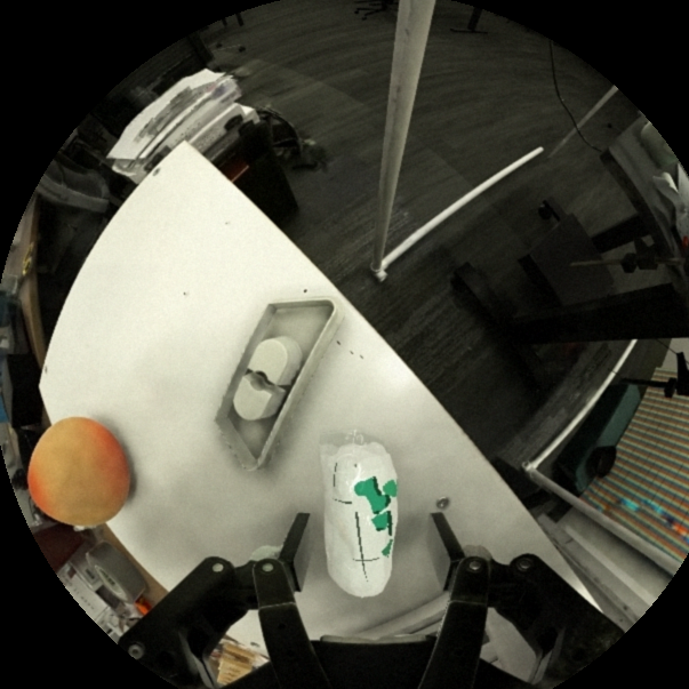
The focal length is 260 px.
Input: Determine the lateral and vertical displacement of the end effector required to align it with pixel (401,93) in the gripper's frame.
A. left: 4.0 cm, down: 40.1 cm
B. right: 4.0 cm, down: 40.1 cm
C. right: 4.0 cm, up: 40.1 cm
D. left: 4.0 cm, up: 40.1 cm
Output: C. right: 4.0 cm, up: 40.1 cm
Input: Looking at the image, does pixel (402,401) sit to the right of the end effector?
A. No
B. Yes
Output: B. Yes
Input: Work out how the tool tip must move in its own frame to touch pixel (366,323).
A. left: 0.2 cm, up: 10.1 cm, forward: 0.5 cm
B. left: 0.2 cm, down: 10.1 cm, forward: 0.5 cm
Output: A. left: 0.2 cm, up: 10.1 cm, forward: 0.5 cm
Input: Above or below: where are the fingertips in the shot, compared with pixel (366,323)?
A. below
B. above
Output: A. below
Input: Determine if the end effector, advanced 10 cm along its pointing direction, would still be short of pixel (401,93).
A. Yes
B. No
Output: B. No
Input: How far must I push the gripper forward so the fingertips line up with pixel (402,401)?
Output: 0.5 cm
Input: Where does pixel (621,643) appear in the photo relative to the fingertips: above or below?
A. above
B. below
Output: B. below
